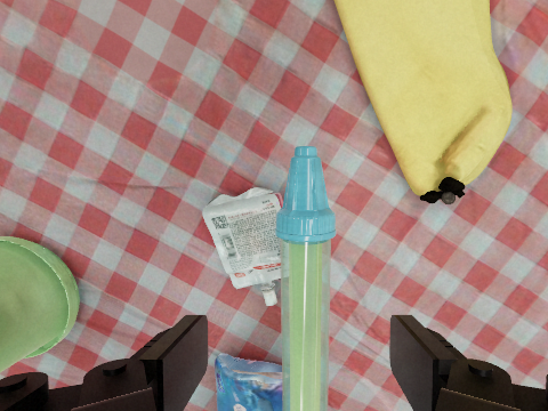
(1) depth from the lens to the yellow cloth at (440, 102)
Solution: about 30.7cm
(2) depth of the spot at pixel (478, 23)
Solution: about 29.7cm
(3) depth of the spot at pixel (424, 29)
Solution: about 30.4cm
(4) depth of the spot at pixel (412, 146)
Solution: about 31.6cm
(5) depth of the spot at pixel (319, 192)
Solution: about 14.9cm
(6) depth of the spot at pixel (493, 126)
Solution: about 28.4cm
